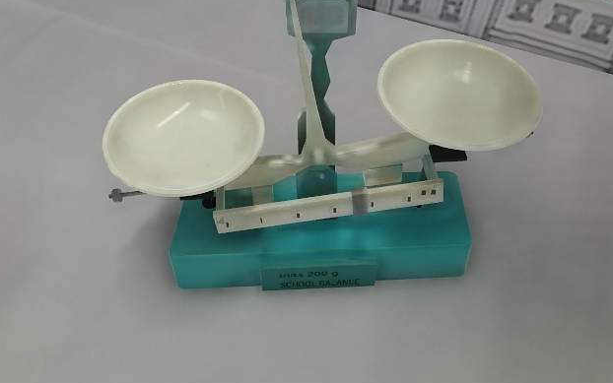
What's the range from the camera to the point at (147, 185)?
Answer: 21.2 centimeters
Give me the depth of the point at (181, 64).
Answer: 39.1 centimeters
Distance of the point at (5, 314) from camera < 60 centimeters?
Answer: Yep
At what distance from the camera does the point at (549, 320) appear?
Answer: 26.8 centimeters
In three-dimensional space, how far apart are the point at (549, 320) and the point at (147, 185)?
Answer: 21.0 centimeters
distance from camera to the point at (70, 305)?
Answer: 26.8 centimeters
